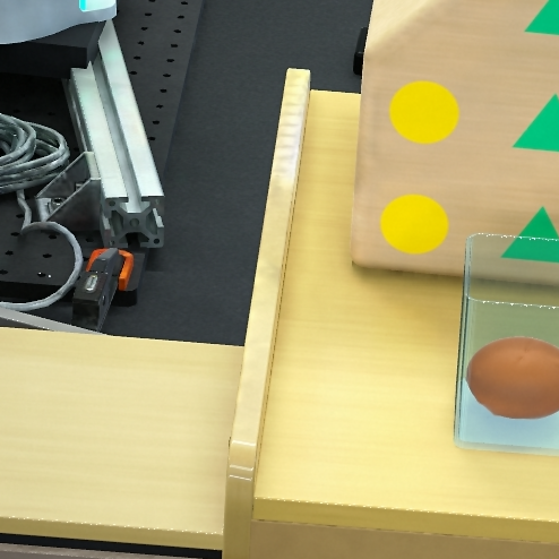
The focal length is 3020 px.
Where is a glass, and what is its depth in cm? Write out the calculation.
Position in the image: (542, 397)
Edge pixels: (520, 453), (538, 237)
Span in pixels = sqrt((538 - 520)^2 + (453 - 237)^2) = 217 px
True span: about 9.6 cm
Depth = focal length * true span / span in pixels = 3020 * 9.6 / 217 = 133.6 cm
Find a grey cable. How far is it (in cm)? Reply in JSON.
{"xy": [24, 142], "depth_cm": 209.4}
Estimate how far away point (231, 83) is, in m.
2.266
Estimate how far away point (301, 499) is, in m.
1.278
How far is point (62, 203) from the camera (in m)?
2.021
